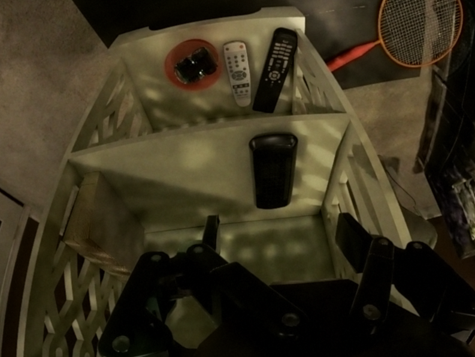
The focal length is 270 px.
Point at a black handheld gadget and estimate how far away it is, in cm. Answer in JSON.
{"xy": [278, 164], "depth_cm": 32.5}
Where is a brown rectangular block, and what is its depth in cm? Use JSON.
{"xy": [97, 204], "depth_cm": 31.3}
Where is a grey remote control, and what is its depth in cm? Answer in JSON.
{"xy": [238, 87], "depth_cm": 54.7}
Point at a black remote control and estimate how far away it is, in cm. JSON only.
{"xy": [266, 102], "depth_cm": 58.4}
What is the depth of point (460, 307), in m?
0.07
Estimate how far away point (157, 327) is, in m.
0.07
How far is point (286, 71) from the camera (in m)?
0.51
